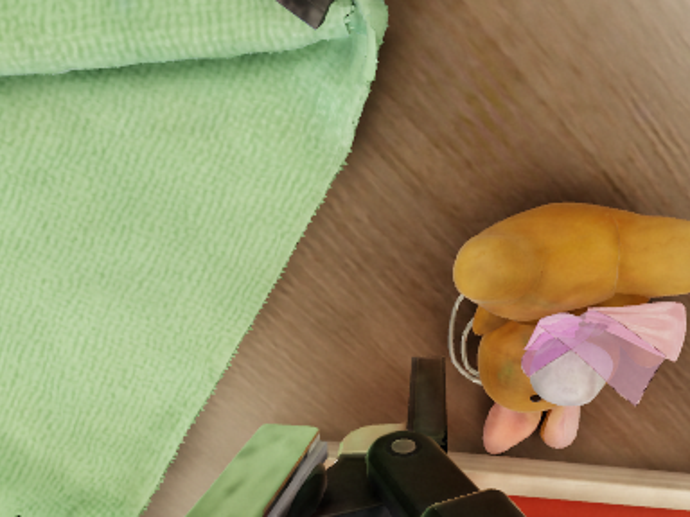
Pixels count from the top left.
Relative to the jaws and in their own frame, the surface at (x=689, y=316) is 1.5 in to the right, 0.2 in up and 1.3 in forward.
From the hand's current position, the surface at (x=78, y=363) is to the left.
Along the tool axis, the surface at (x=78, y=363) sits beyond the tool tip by 1.4 in.
